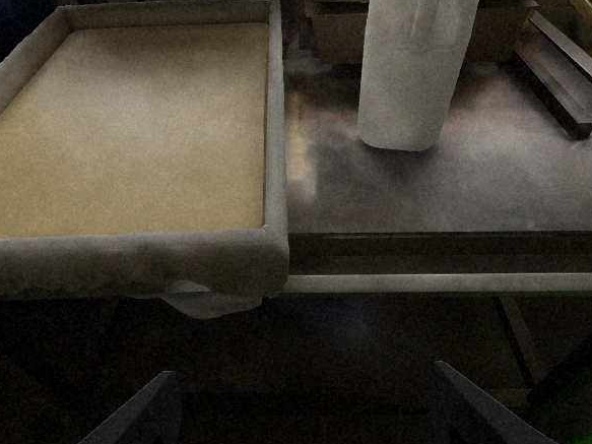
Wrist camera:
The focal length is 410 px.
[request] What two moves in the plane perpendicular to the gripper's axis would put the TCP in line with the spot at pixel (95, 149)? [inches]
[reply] To line the gripper up with the spot at pixel (95, 149) in its own frame, it should move 8.5 in left and 1.0 in down.
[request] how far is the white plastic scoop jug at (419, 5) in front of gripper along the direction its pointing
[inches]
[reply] Only counting the approach direction, the white plastic scoop jug at (419, 5) is forward of the fingertip plane by 13.9 in.
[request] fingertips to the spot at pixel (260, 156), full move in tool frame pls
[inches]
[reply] Measured from the fingertips in the gripper's frame, the spot at pixel (260, 156) lies 1.4 in left, 1.1 in down and 13.1 in forward.
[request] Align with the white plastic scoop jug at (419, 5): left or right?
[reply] Aligning the TCP with the white plastic scoop jug at (419, 5) requires a shift to the right.
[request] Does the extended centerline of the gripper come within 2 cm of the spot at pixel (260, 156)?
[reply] No
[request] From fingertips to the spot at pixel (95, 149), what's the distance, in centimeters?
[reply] The spot at pixel (95, 149) sits 41.4 cm from the gripper's fingertips.
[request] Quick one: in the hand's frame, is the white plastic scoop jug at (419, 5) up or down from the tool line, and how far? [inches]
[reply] The up/down offset of the white plastic scoop jug at (419, 5) from the tool axis, in the tool frame, is 4.4 in up.
